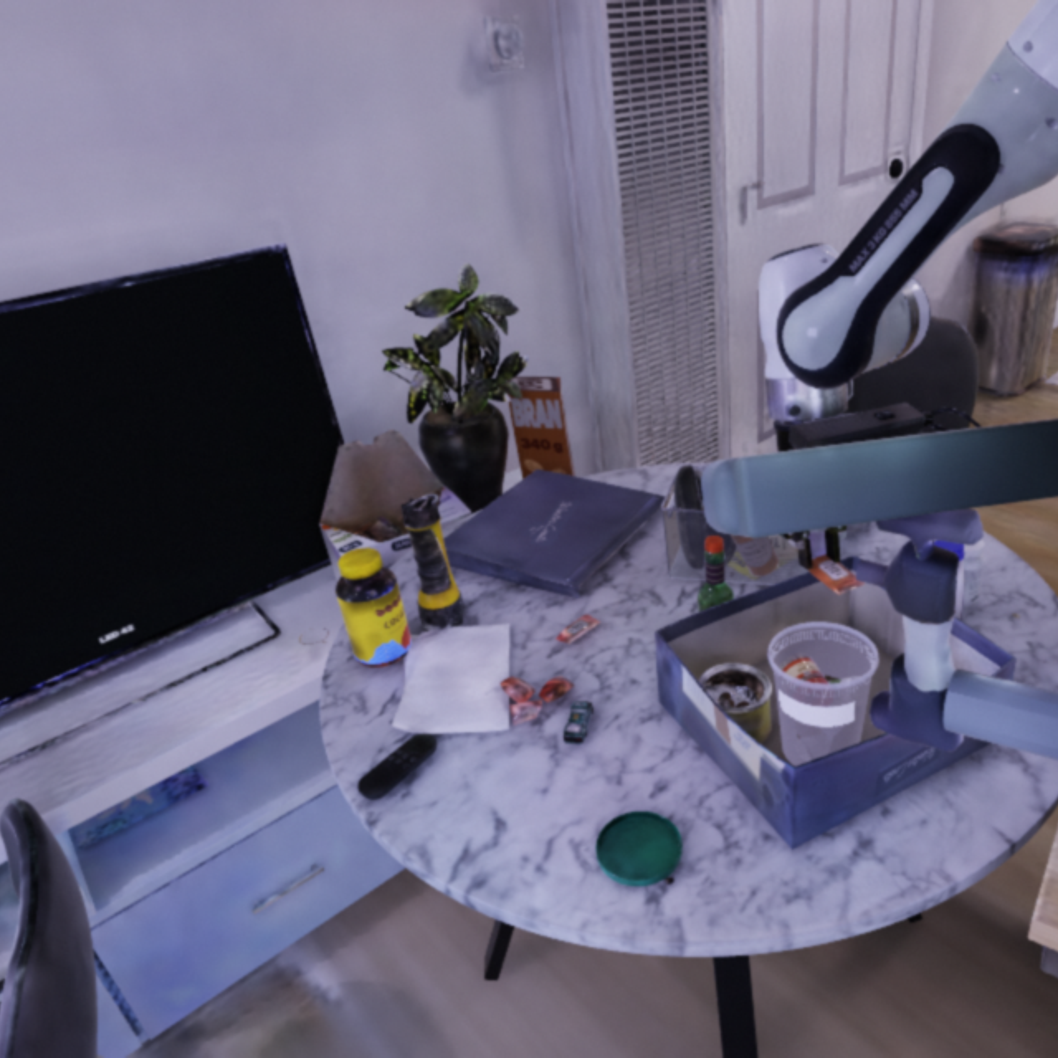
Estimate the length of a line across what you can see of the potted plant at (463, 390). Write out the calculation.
Actual span ≈ 26.1 cm
Edges: (406, 416), (527, 362)
Apparent span = √((527 - 406)² + (416 - 362)²) = 133 px
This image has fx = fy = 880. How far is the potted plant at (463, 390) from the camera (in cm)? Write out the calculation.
Distance from the camera = focal length × actual span / apparent span = 880 × 26.1 / 133 = 172.7 cm
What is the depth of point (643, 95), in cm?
201.6
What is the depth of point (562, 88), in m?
2.012
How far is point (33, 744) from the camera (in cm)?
135.5
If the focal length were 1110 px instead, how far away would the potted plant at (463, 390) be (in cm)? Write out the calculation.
Distance from the camera = focal length × actual span / apparent span = 1110 × 26.1 / 133 = 217.8 cm
